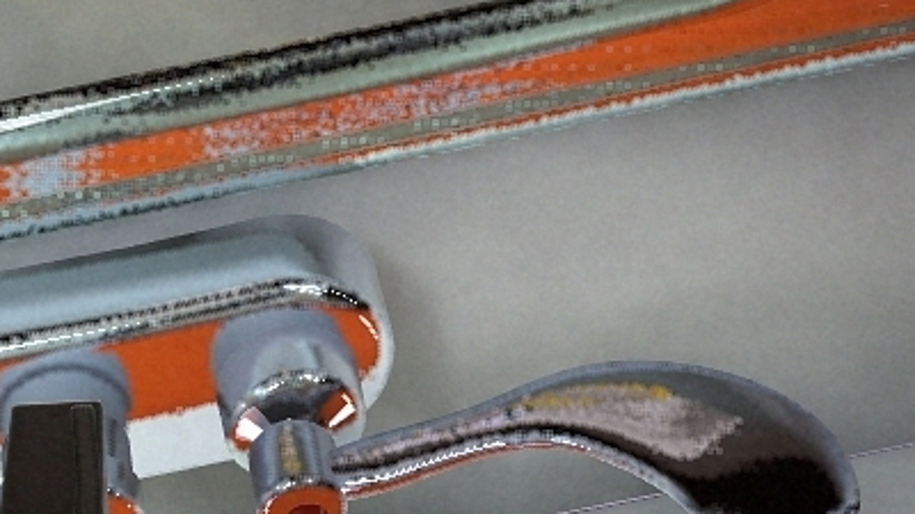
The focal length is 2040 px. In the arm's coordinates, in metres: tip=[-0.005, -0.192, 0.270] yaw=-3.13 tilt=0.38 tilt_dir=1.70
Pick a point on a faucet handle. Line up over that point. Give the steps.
Faucet handle: pixel (740, 480)
Going straight down, the gripper lands: above the picture
Gap right in the picture ≈ 0.089 m
Gap up in the picture ≈ -0.161 m
Picture right, in the arm's axes = (cos(yaw), sin(yaw)) = (cos(-3.13), sin(-3.13)) = (-1.000, -0.012)
Picture up, in the arm's axes = (-sin(yaw), cos(yaw)) = (0.012, -1.000)
Move = gap right * picture right + gap up * picture up = 0.089 * (-1.000, -0.012) + (-0.161) * (0.012, -1.000) = (-0.091, 0.160) m
Target = tip + move = (-0.005, -0.192) + (-0.091, 0.160) = (-0.096, -0.032) m
Length of the move = sqrt((-0.091)^2 + 0.160^2) = 0.184 m
Lined up before the move (within 0.02 m)? 0.184 >= 0.02, so no
